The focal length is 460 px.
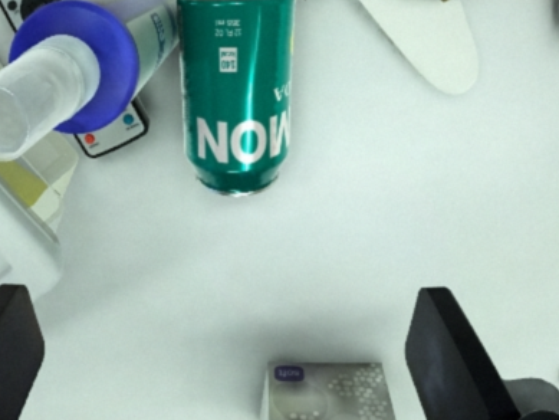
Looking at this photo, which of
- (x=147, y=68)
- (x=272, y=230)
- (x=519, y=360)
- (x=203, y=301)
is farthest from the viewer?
(x=519, y=360)

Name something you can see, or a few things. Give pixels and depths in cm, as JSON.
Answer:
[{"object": "green can", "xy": [223, 145], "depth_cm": 24.3}, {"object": "spray bottle", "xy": [88, 32], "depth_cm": 13.6}]

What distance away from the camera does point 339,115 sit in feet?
1.00

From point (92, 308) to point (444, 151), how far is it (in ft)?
1.07

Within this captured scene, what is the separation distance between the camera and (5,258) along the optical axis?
0.20 m

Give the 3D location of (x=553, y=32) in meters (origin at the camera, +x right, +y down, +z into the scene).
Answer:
(0.203, -0.128, 0.277)

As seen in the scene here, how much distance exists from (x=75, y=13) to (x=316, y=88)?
18.6cm

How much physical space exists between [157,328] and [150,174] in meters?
0.16

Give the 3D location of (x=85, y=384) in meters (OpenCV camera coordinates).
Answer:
(-0.208, 0.192, 0.441)

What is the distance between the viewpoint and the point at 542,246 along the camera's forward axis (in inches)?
14.81

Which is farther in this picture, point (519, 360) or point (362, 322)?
point (519, 360)

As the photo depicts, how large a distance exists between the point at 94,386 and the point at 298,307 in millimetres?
246

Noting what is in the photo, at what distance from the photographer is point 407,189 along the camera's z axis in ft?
1.11

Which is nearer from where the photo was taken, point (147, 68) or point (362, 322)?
point (147, 68)

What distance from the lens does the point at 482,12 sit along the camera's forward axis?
270mm

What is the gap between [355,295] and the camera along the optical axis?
38.9 cm

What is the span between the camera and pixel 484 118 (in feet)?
1.02

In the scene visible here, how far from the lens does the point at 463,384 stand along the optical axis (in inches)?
2.81
